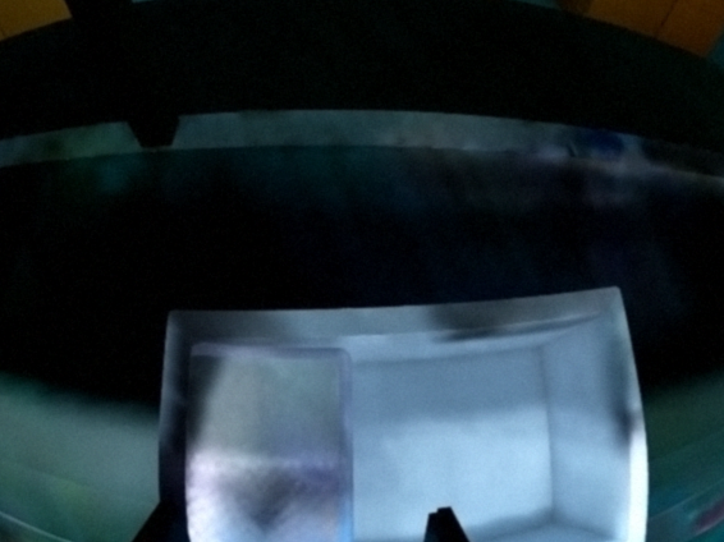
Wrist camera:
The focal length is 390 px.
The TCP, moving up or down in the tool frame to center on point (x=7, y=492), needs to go 14.8 centimetres down.
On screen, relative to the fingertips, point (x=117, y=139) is higher.
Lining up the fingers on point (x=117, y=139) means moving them 23.0 centimetres to the left and 18.5 centimetres up.
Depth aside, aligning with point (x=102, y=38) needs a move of 17.4 centimetres to the left and 24.4 centimetres up.
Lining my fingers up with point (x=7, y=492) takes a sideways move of 28.8 centimetres to the left.
